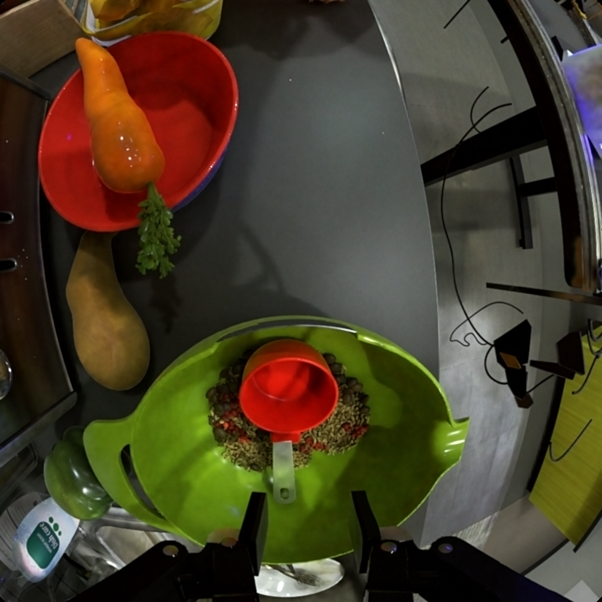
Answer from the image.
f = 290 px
Input: From the tips of the fingers, how far is it to the butternut squash near (x=108, y=325)?
Output: 15.2 centimeters
Input: How far ahead along the tool axis is the red measuring cup near (x=300, y=375) from the TCP?
Output: 8.7 centimeters
Input: In the wrist-mounted camera's picture, how far above or below the tool's aim does the red measuring cup near (x=300, y=375) appear?
Output: Up: 4.5 centimeters
